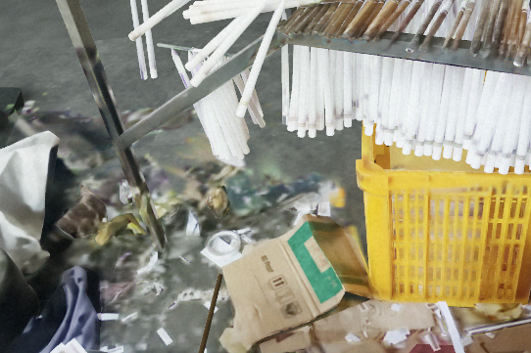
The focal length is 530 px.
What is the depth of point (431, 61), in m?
0.65
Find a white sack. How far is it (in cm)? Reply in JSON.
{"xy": [27, 177], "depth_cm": 140.5}
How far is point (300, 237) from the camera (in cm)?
120.9
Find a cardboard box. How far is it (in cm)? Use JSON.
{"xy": [301, 280], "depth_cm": 112.7}
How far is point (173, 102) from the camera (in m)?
0.93
